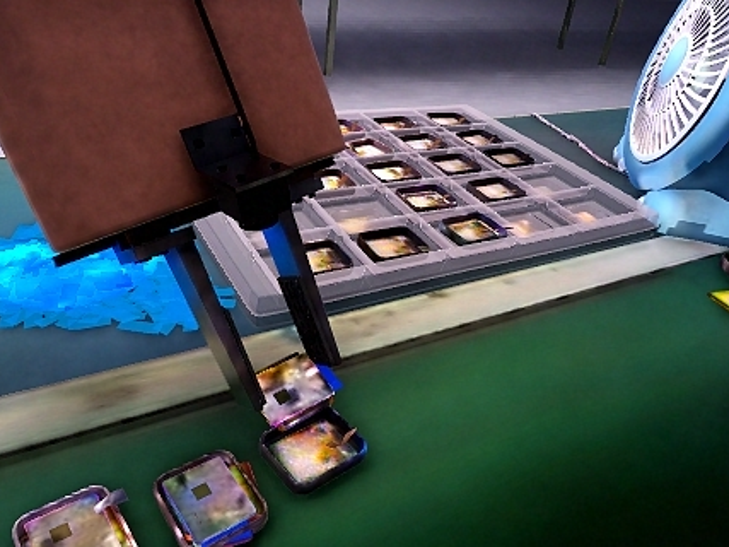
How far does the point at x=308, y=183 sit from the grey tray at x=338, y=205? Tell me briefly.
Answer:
About 21.8 cm apart.
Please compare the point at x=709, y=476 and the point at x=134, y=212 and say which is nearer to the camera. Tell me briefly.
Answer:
The closer one is the point at x=134, y=212.
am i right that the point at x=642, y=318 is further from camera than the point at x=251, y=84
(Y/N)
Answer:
Y
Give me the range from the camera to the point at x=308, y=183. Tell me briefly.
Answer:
That's 30.6 cm.
